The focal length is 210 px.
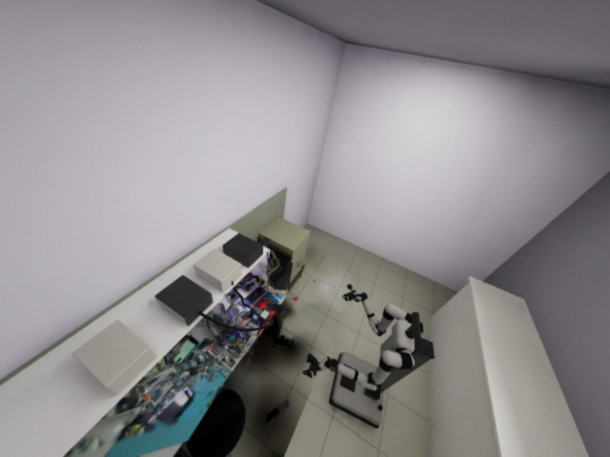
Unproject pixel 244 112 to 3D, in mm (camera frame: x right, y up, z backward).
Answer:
(-450, 862, -1539)

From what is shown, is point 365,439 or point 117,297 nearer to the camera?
point 117,297

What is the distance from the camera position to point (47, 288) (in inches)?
36.84

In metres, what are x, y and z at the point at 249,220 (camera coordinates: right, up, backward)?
(-0.585, 0.085, -2.172)

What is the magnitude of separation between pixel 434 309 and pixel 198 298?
3302 millimetres

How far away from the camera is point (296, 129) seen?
2.322 m

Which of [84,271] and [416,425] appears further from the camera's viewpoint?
[416,425]

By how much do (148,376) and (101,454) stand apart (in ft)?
1.179

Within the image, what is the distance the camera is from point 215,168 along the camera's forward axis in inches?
59.65

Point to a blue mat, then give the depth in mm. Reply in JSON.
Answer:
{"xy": [152, 432], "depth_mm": 1217}

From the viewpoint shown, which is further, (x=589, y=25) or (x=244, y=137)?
(x=244, y=137)

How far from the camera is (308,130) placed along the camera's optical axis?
2.580 m

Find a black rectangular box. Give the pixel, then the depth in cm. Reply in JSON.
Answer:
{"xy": [239, 252], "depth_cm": 157.5}

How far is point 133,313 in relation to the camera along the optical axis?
48.15 inches

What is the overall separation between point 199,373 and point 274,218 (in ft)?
5.644

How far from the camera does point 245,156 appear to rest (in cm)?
174.8

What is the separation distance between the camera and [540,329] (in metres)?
2.012

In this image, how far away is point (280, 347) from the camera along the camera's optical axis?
2.391 meters

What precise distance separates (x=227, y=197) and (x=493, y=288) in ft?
9.940

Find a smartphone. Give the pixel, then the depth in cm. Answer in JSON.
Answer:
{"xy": [175, 402], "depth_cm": 132.0}
